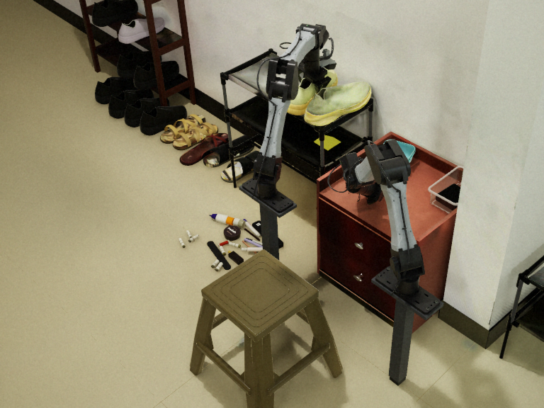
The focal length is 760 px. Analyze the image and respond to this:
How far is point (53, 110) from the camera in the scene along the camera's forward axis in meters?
3.851

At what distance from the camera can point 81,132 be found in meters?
3.697

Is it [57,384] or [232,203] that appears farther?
[232,203]

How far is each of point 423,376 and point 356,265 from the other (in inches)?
17.36

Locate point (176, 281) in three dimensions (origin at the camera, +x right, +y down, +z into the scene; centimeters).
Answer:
(-36.5, 29.7, 290.8)

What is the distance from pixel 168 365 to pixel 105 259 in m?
0.609

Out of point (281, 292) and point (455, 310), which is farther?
point (455, 310)

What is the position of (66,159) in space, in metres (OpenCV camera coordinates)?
(-0.953, -0.206, 3.531)

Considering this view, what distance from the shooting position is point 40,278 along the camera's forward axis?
2.951 metres

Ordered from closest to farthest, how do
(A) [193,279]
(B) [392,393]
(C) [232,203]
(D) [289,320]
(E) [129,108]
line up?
(B) [392,393] < (D) [289,320] < (A) [193,279] < (C) [232,203] < (E) [129,108]

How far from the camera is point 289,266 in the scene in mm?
2943

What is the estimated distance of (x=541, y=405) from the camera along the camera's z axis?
7.956 feet

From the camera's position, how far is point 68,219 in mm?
3211

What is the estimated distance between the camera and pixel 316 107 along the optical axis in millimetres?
2632

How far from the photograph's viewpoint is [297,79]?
97.05 inches

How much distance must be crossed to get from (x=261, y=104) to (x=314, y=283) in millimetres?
782

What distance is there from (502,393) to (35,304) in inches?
66.77
